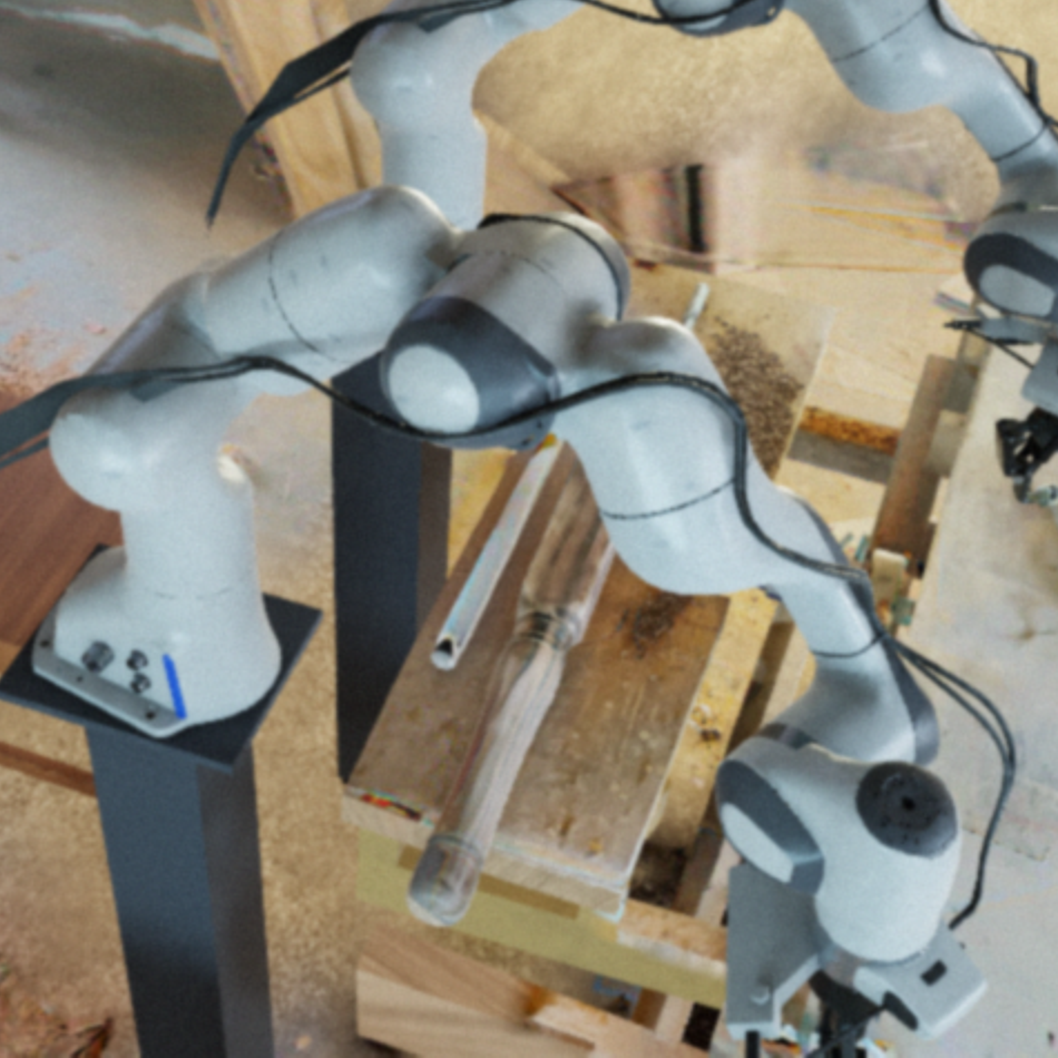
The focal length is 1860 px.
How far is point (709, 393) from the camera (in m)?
1.185
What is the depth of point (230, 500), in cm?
149.8
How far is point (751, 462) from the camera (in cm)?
122.8
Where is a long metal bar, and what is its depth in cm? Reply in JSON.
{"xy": [549, 453], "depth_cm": 204.3}
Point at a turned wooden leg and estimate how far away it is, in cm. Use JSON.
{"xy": [448, 863], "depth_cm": 161.8}
